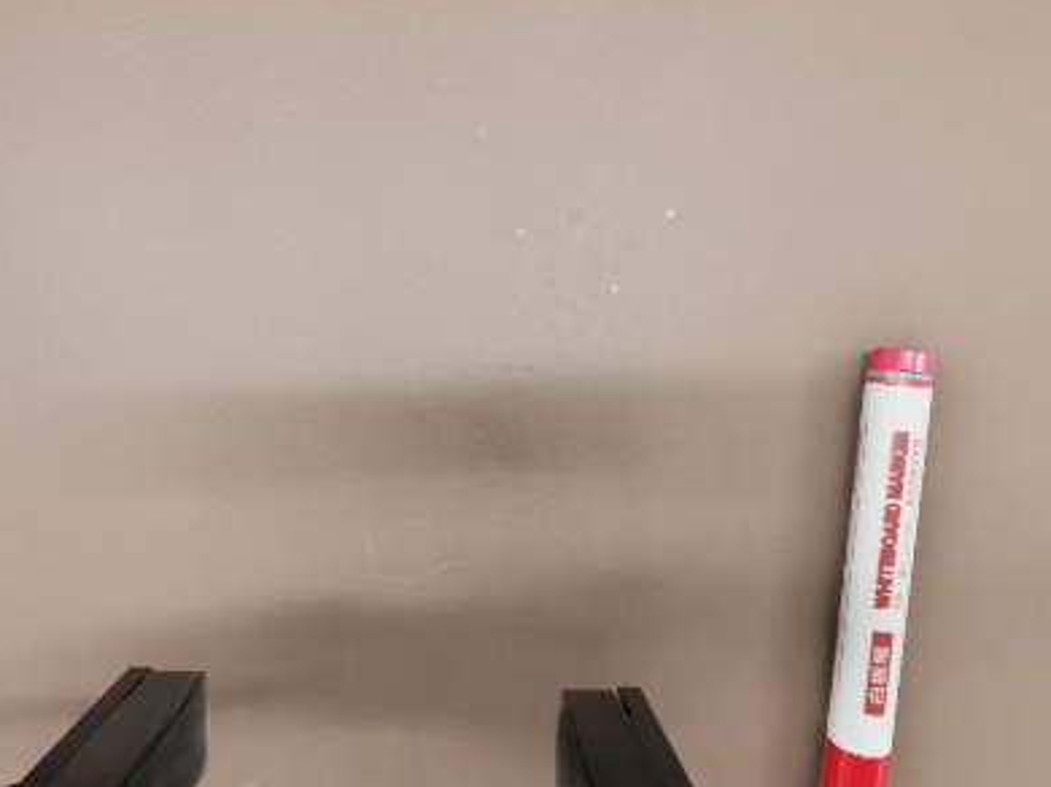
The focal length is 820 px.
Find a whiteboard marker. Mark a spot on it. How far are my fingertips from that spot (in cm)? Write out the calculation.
Where the fingertips would meet: at (388, 701), depth: about 17.1 cm
Whiteboard marker: at (871, 707), depth: about 22.7 cm
Forward = object depth - fingertip depth = 22.7 - 17.1 = 5.6 cm
Right of the fingertips: about 13.0 cm
Down from the fingertips: about 2.4 cm
Total distance = sqrt(forward^2 + right^2 + down^2) = sqrt(5.6^2 + 13.0^2 + 2.4^2) = 14.4 cm
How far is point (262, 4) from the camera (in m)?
0.231
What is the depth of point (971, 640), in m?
0.243
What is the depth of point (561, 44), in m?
0.232
